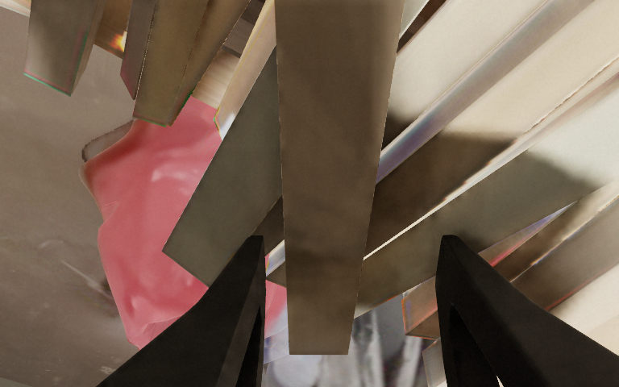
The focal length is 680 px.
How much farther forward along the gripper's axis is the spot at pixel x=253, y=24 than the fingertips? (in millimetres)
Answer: 72 mm
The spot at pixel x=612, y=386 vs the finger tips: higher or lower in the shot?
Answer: lower
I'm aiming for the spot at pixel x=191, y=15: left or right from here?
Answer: left
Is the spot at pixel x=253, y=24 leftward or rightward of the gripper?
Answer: left
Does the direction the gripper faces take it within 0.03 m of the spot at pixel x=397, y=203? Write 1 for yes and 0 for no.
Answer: 1
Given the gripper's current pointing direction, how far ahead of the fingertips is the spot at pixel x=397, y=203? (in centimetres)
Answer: 0.7 cm
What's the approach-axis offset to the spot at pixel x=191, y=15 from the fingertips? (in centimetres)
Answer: 3.5 cm
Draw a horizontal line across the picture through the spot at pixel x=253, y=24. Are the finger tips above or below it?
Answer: below
